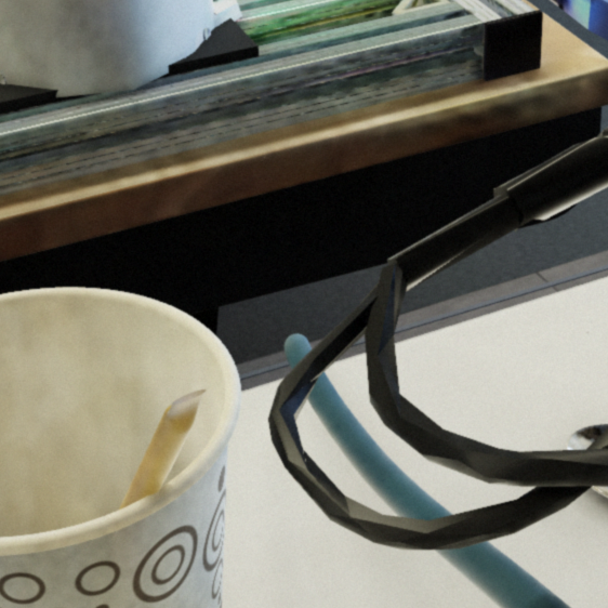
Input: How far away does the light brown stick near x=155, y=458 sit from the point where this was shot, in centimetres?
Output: I'd say 26.6 cm.
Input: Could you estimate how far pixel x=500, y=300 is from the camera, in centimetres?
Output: Its depth is about 209.5 cm.
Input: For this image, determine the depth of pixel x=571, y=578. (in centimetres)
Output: Depth: 41.7 cm.
